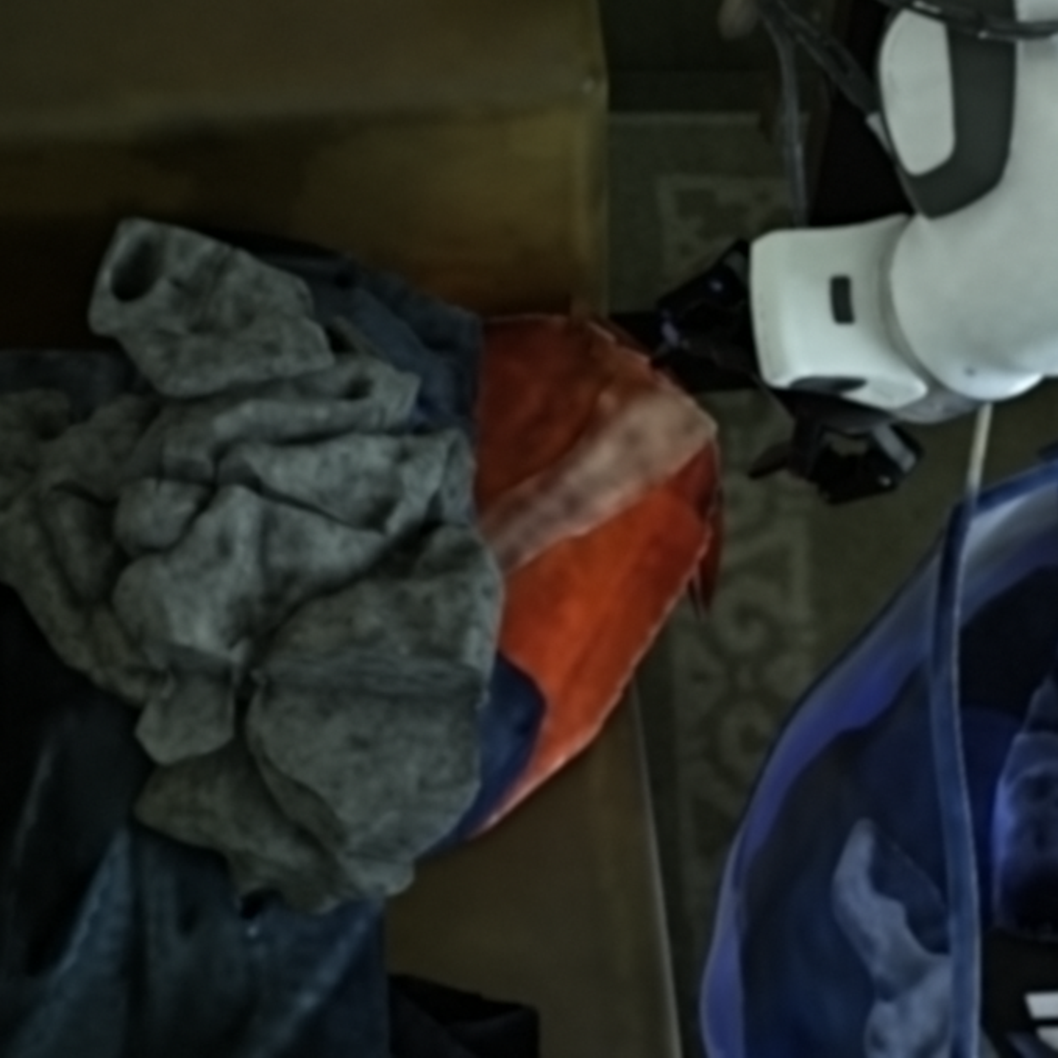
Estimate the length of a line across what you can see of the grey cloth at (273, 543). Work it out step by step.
True span ≈ 18.6 cm
Edge pixels: (125, 701), (416, 392)
Span in the image = √((416 - 125)² + (701 - 392)²) = 424 px
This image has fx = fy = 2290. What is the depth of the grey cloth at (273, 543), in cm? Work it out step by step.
Distance from the camera = focal length · true span / span in the image = 2290 · 18.6 / 424 = 100.5 cm
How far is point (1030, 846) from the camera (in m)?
1.19
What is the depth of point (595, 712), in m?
1.27
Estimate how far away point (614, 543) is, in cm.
131.2
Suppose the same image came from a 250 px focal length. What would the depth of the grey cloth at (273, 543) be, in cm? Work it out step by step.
Distance from the camera = focal length · true span / span in the image = 250 · 18.6 / 424 = 11.0 cm
